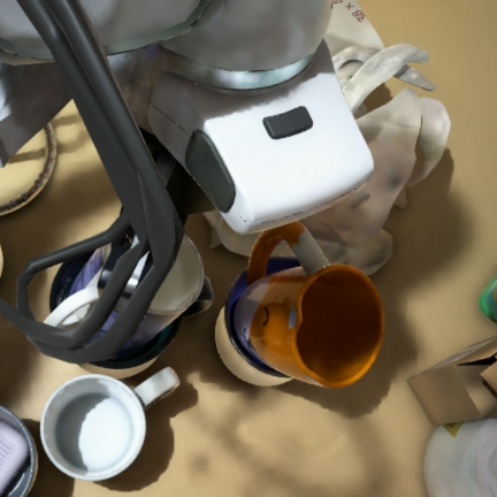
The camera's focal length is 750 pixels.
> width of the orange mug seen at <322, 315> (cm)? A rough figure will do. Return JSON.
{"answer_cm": 11}
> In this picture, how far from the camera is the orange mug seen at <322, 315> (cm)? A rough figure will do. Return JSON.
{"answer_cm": 59}
